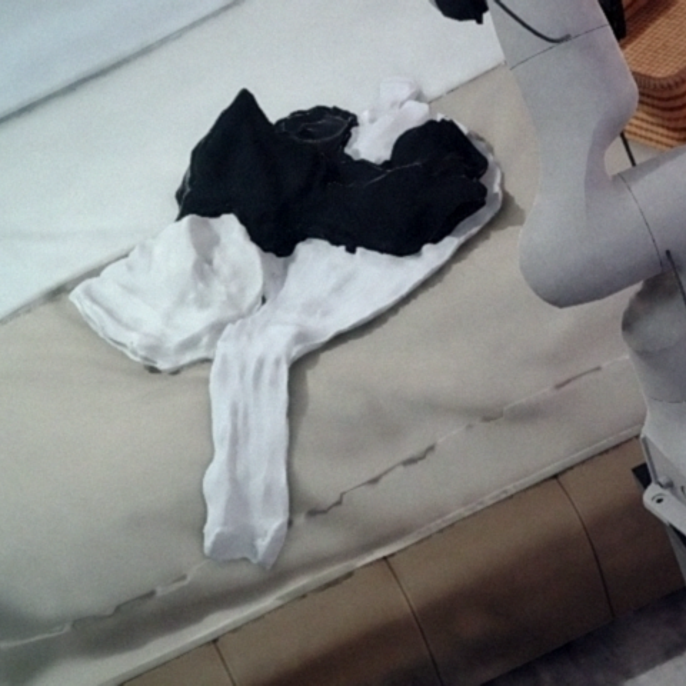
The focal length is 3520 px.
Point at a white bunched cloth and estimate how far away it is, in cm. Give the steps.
Position in the image: (200, 287)
Opposite edges: (120, 349), (238, 221)
Size in pixels = √((238 - 120)² + (349 - 221)²) = 174 px
Real size ≈ 21.3 cm
Distance from the camera = focal length × real size / size in pixels = 3520 × 21.3 / 174 = 430.9 cm
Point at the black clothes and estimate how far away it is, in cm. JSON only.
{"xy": [286, 179], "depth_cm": 426.0}
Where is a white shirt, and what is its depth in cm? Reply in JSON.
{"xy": [245, 415], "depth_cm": 411.0}
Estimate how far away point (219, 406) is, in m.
4.112
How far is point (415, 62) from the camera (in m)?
4.530
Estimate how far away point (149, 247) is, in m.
4.309
